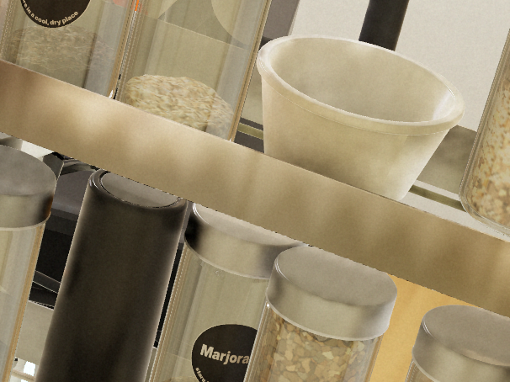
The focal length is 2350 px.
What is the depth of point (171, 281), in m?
1.912
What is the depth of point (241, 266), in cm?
82.9
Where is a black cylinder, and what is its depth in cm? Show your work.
Location: (88, 337)
Edges: (46, 338), (148, 364)
Span in pixels = √((148 − 46)² + (364 − 338)²) = 105 px
Real span ≈ 3.9 cm
Depth = focal length × real span ÷ span in pixels = 2350 × 3.9 ÷ 105 = 87.3 cm
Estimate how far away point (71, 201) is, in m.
1.897
